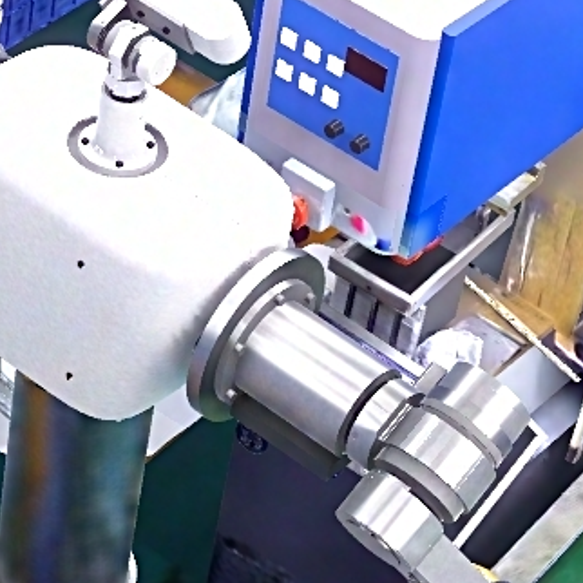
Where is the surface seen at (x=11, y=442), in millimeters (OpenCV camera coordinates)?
(-276, 149, 2524)

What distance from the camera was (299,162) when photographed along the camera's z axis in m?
2.636

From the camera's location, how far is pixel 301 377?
2.224 meters

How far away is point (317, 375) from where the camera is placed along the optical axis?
221.9cm

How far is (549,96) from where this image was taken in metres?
2.709

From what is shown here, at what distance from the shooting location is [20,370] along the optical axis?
239.1 cm

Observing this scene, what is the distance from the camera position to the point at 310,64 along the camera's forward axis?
255.6 cm

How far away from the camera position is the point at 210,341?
222.0 cm

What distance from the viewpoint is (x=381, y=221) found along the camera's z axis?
2.600m

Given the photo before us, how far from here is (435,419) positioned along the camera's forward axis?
7.149 ft

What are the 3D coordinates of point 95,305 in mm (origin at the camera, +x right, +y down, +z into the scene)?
(-174, 12, 2264)
